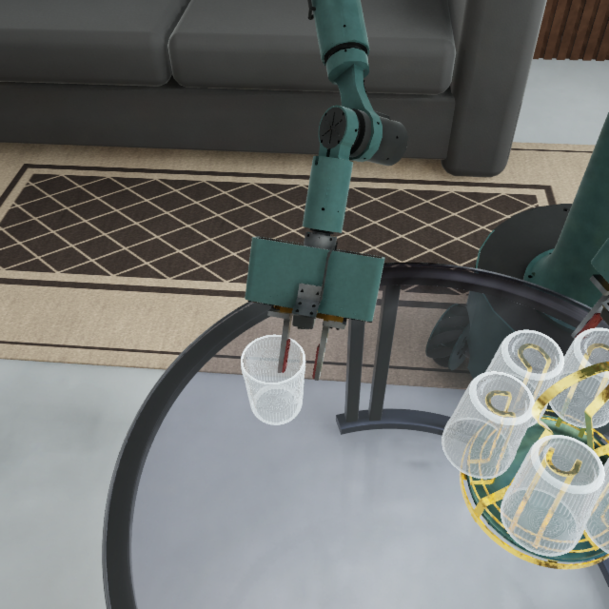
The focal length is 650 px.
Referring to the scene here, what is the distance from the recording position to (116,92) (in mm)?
1875

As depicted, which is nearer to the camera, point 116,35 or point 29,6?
point 116,35

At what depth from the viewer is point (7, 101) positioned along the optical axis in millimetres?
1930

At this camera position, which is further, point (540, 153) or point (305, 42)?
point (540, 153)

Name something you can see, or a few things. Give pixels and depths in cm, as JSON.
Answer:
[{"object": "gold cup rack", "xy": [481, 508], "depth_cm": 72.3}, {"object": "clear glass tumbler", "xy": [558, 480], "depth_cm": 57.8}]

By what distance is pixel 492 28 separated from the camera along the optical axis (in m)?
1.625

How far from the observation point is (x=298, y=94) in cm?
182.9

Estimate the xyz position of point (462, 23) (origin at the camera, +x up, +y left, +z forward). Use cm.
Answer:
(72.5, -40.8, 166.3)

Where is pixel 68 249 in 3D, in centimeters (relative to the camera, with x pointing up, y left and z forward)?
(14.9, 64.5, 176.0)

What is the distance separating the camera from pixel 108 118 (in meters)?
1.938

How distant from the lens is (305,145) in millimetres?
1938

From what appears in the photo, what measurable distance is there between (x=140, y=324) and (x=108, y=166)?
2.359 ft

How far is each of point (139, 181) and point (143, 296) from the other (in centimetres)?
51.5

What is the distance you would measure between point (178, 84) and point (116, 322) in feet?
2.455

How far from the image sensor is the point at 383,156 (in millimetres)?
760

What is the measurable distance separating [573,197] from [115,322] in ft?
4.380

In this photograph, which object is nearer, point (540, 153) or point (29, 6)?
point (29, 6)

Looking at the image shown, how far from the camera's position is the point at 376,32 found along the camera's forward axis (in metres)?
1.711
